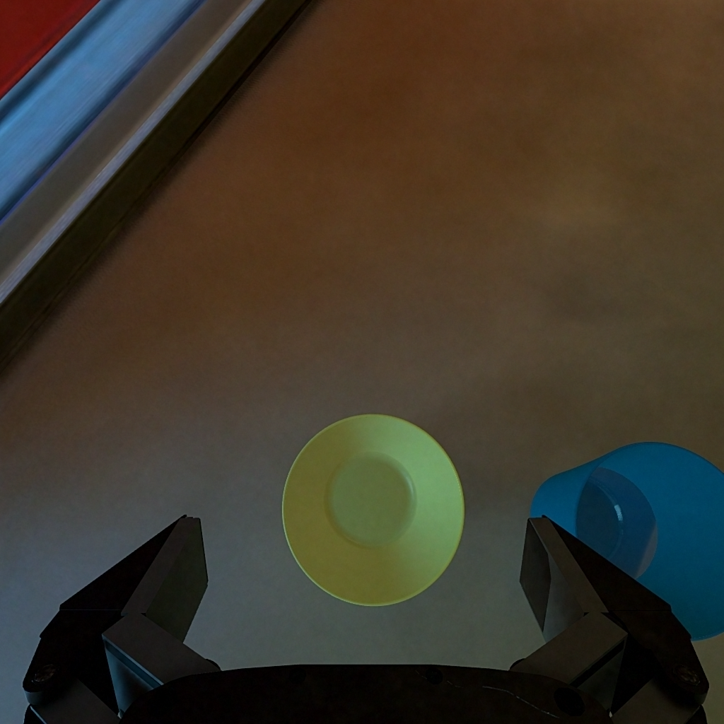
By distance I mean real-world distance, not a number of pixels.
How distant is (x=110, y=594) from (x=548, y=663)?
0.347ft

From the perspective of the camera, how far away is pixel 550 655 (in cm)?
9.4

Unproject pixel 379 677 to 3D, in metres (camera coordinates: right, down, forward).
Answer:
(0.003, 0.056, 0.077)

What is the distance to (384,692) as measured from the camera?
74mm

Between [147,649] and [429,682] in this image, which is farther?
[147,649]

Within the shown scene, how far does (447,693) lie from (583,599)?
0.176ft

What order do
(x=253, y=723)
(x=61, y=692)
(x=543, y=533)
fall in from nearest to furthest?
(x=253, y=723)
(x=61, y=692)
(x=543, y=533)

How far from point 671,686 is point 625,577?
28mm

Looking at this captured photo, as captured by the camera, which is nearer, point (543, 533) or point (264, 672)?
point (264, 672)

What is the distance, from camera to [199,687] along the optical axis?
0.075m

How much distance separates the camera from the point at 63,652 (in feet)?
0.314

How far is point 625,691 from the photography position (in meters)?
0.107

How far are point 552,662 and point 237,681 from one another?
6.5cm

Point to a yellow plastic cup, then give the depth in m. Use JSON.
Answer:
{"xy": [351, 492], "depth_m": 0.269}

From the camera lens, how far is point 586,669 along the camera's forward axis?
92mm

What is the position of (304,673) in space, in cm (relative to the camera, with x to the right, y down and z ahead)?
(-1.0, 5.6, 7.8)

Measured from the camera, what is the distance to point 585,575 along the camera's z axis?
116mm

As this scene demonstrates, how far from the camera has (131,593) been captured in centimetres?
11.1
